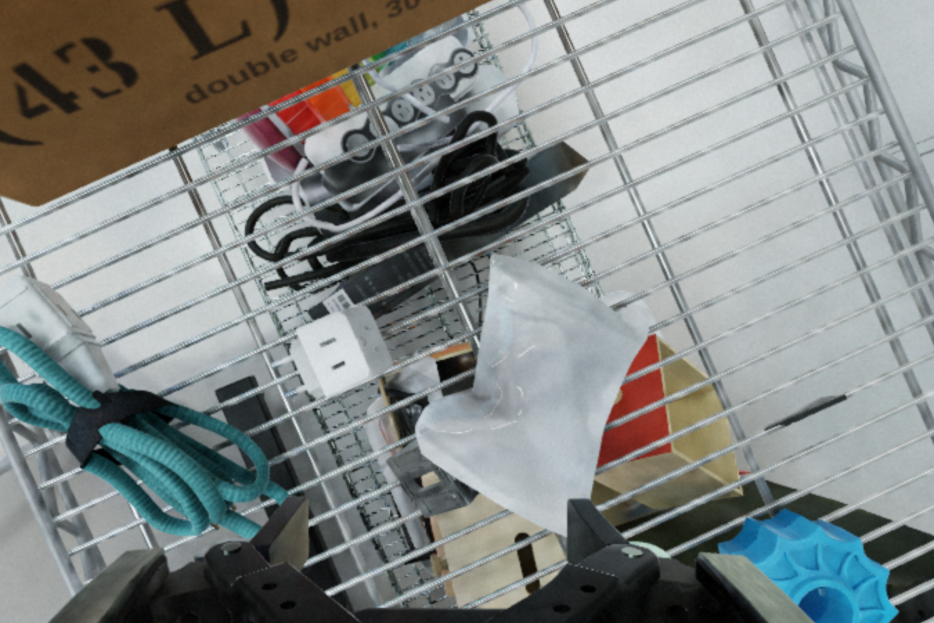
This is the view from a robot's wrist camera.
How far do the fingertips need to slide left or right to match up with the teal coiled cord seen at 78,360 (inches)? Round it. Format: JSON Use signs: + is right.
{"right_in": -7}
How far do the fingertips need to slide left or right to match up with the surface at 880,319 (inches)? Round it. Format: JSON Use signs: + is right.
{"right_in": 10}
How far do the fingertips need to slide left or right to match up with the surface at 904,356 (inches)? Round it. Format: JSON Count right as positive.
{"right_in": 11}
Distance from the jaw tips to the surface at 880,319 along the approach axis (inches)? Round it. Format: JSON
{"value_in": 5}
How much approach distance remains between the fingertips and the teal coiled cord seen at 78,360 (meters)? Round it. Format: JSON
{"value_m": 0.06}
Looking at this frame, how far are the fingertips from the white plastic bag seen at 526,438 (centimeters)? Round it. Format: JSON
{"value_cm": 7}
